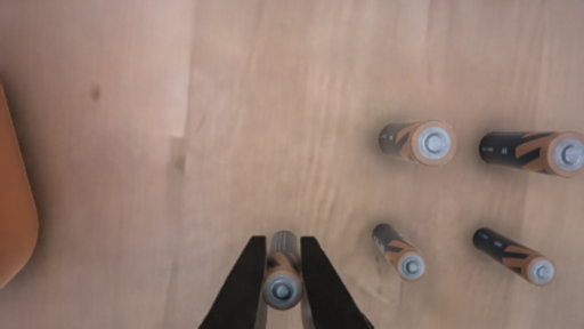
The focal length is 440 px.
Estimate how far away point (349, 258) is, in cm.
18.5
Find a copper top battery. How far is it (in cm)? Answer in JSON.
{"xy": [432, 149], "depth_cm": 13.2}
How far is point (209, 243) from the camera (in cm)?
18.5
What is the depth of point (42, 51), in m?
0.178
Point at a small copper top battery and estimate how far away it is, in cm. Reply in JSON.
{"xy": [512, 258], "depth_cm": 15.1}
